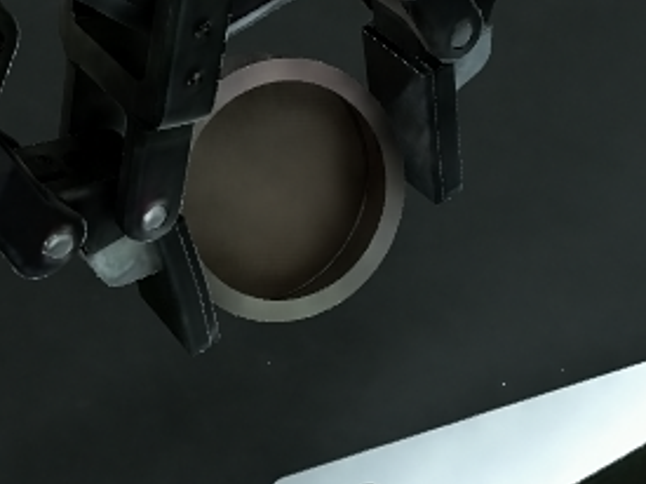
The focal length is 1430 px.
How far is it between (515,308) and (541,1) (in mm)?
118

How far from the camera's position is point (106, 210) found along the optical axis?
24.9cm

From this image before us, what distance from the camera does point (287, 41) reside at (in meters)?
0.429

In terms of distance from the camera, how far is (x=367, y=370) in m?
0.357

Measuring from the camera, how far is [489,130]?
40.9 cm

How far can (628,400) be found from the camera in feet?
1.083

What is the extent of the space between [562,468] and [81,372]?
0.387ft

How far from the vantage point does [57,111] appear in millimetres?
408

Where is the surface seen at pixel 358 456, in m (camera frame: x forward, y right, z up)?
(0.318, 0.007, -0.047)

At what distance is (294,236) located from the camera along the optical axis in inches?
12.37

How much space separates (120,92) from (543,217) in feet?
0.590

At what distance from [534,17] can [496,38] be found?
0.015m

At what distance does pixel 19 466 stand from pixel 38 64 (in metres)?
0.135

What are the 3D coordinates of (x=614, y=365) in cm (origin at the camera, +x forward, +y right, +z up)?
(36.1, 7.1, -3.0)

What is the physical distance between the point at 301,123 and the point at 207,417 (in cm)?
8.1

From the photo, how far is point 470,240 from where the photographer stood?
0.384m

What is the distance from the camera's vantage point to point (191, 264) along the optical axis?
26.6 centimetres

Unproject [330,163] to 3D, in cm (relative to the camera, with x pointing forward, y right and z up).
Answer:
(31.5, 0.1, 1.7)
